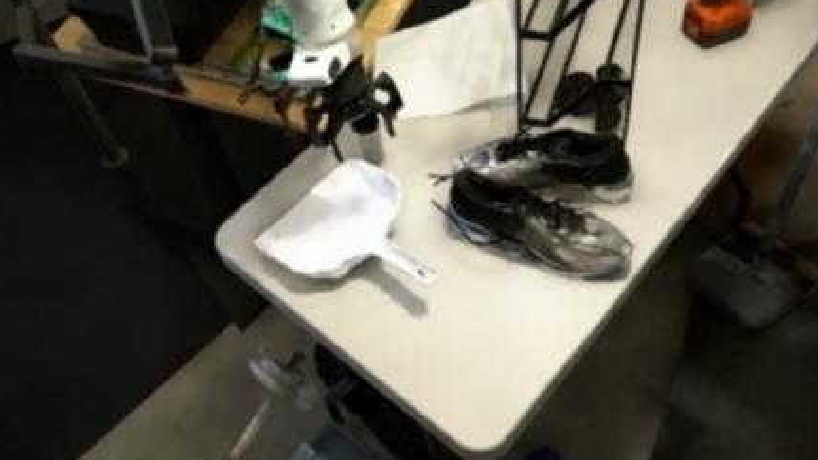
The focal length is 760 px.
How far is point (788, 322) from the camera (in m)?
1.892
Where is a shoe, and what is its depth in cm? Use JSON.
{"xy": [591, 247], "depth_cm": 112.9}
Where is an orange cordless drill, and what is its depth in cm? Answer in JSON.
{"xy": [731, 21], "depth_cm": 137.6}
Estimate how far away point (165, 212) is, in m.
2.475
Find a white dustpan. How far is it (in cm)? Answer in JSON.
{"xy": [360, 207], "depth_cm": 133.6}
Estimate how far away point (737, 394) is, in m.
1.808
